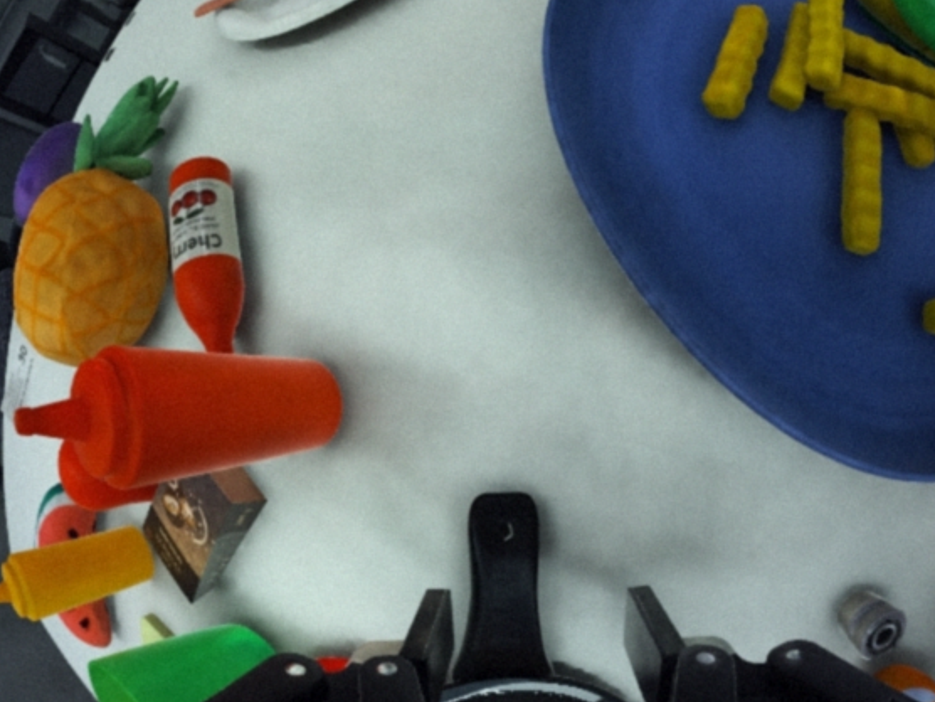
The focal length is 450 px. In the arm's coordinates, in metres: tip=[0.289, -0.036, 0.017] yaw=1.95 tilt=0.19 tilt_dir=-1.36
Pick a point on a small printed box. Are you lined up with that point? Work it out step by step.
Small printed box: pixel (177, 522)
Where the gripper would land: (551, 577)
Offset right in the image ≈ -0.165 m
Offset up in the image ≈ 0.000 m
Image right, in the arm's axes = (cos(yaw), sin(yaw)) = (cos(1.95), sin(1.95)) = (-0.370, 0.929)
Image up, in the arm's axes = (-sin(yaw), cos(yaw)) = (-0.929, -0.370)
Move = offset right × image right + offset up × image up = -0.165 × (-0.370, 0.929) + 0.000 × (-0.929, -0.370) = (0.061, -0.153) m
Target = tip + move = (0.289, -0.036) + (0.061, -0.153) = (0.350, -0.189) m
Length of the move = √(0.061² + (-0.153)²) = 0.165 m
Lined up (within 0.02 m)? 0.165 ≥ 0.02, so no
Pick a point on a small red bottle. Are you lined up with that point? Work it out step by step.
Small red bottle: pixel (192, 224)
Where the gripper would land: (551, 577)
Offset right in the image ≈ -0.141 m
Offset up in the image ≈ 0.129 m
Image right, in the arm's axes = (cos(yaw), sin(yaw)) = (cos(1.95), sin(1.95)) = (-0.370, 0.929)
Image up, in the arm's axes = (-sin(yaw), cos(yaw)) = (-0.929, -0.370)
Move = offset right × image right + offset up × image up = -0.141 × (-0.370, 0.929) + 0.129 × (-0.929, -0.370) = (-0.068, -0.179) m
Target = tip + move = (0.289, -0.036) + (-0.068, -0.179) = (0.221, -0.215) m
Length of the move = √((-0.068)² + (-0.179)²) = 0.191 m
Lined up (within 0.02 m)? 0.191 ≥ 0.02, so no
